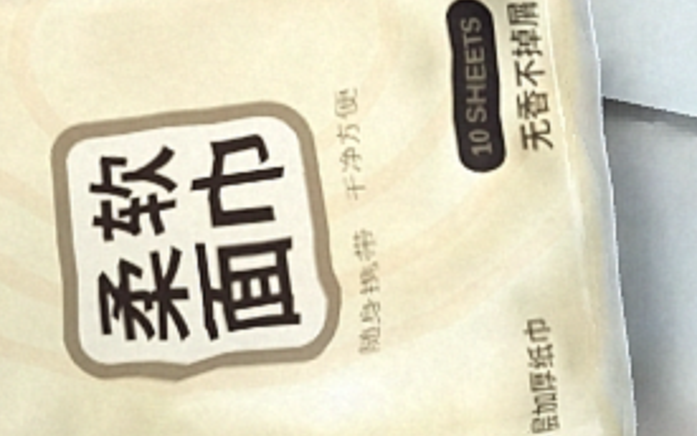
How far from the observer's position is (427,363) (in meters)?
0.57

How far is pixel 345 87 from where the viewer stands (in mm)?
572

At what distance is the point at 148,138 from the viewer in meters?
0.57

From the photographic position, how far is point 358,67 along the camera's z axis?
1.879 ft

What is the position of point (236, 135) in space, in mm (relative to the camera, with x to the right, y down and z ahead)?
(-10, -7, 570)

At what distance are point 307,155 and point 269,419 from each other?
24 millimetres

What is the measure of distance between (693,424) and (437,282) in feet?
0.14

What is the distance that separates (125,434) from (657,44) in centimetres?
7.3

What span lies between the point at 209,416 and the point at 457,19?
0.141ft

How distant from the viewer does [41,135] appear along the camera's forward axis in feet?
1.87

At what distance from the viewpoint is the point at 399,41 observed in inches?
22.56

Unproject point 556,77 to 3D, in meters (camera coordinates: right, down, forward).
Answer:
(0.019, -0.013, 0.574)

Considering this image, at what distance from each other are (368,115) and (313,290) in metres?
0.02

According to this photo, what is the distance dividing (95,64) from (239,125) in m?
0.01

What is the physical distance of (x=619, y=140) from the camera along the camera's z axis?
1.991 feet

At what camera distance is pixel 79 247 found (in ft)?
1.86

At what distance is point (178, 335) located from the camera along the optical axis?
0.57 metres

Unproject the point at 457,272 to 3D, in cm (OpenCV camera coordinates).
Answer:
(1.0, 0.5, 57.1)
